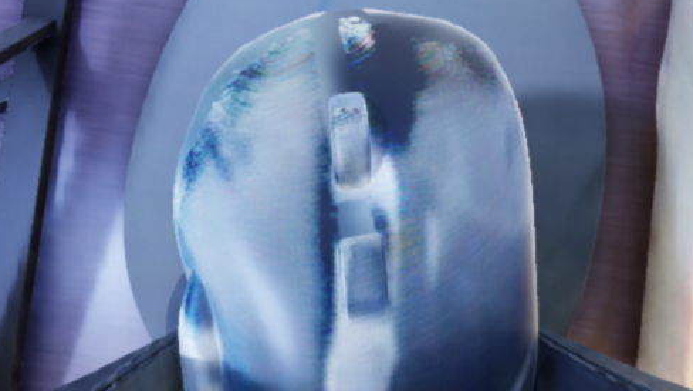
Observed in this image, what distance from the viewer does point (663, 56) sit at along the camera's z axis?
192 mm

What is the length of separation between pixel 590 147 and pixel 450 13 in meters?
0.074

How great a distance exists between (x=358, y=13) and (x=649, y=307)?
0.153 m

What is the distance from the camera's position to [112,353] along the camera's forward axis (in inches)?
7.30

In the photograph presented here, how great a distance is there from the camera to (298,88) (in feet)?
0.293

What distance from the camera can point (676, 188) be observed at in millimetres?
165

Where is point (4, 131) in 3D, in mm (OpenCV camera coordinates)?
(-128, -24, 187)

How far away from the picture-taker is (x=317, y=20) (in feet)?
0.322

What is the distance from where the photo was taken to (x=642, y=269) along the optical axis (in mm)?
188

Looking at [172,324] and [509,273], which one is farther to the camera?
[172,324]

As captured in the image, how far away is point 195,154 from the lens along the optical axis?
0.088 m

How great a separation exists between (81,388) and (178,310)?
122 millimetres

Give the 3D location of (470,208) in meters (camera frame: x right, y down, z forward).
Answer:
(0.020, 0.002, 0.080)

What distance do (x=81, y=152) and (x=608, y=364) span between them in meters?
0.189

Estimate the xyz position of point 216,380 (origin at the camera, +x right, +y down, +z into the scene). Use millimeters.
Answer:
(-21, 30, 82)

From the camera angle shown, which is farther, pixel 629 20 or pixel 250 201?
pixel 629 20

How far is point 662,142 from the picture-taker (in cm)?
18.5

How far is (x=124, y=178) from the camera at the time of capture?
0.192 meters

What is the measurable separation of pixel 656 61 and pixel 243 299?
19.4 cm

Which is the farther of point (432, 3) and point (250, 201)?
point (432, 3)

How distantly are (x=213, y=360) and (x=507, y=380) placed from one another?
0.154ft
